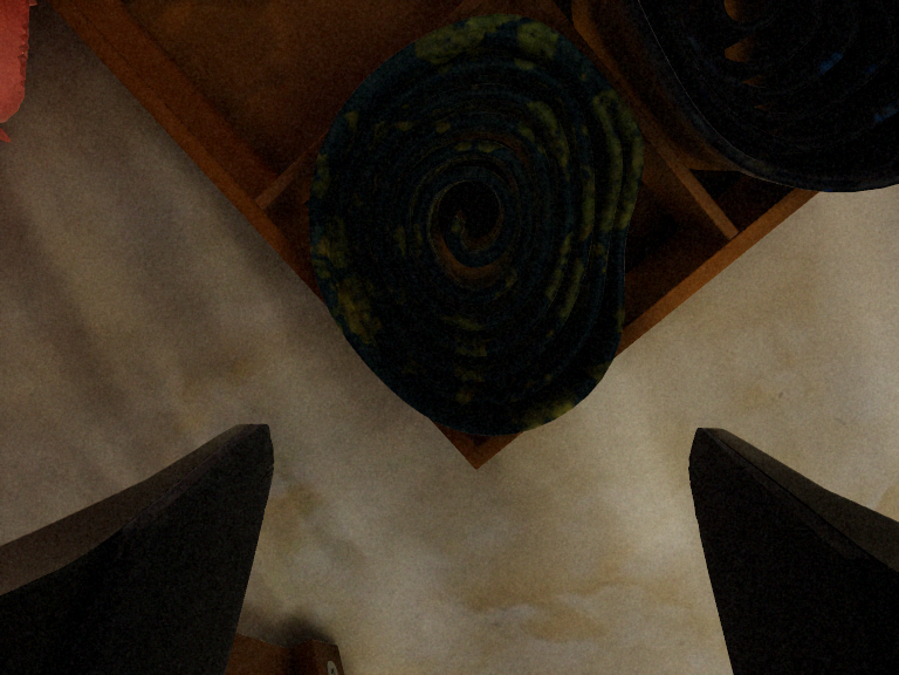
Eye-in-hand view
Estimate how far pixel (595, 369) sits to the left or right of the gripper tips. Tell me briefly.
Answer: For pixel (595, 369): 0.029 meters right.
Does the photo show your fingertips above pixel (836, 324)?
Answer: No.
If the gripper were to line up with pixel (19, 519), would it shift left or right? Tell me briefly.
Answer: For pixel (19, 519), it's left.
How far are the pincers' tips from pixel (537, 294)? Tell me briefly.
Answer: It measures 0.051 meters.
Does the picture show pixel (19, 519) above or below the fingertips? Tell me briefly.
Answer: Pixel (19, 519) appears below the fingertips in the picture.
